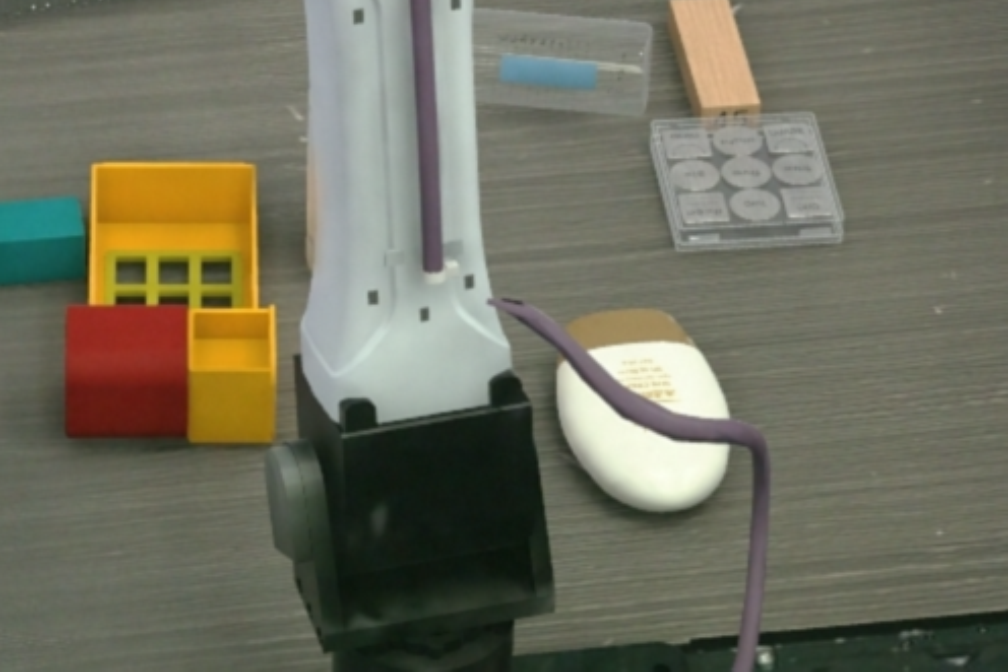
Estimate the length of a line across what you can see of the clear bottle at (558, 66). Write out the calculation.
Actual size ~ 3.7 cm
Edges: (555, 109), (563, 16)
Size in the image = sqrt((563 - 555)**2 + (109 - 16)**2) = 93 px
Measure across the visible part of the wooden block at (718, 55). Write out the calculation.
Actual size ~ 2.7 cm
Edges: (680, 66), (743, 48)
Size in the image = sqrt((743 - 680)**2 + (66 - 48)**2) = 66 px
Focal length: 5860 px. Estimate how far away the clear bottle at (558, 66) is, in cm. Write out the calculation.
Distance = focal length * actual size / size in the image = 5860 * 3.7 / 93 = 233.1 cm
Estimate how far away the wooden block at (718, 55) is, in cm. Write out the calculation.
Distance = focal length * actual size / size in the image = 5860 * 2.7 / 66 = 239.7 cm
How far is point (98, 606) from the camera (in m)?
2.121
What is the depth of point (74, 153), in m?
2.334
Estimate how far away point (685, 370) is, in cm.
219.3
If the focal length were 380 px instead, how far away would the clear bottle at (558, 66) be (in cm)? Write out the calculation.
Distance = focal length * actual size / size in the image = 380 * 3.7 / 93 = 15.1 cm
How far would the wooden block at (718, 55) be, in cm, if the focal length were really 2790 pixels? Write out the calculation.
Distance = focal length * actual size / size in the image = 2790 * 2.7 / 66 = 114.1 cm
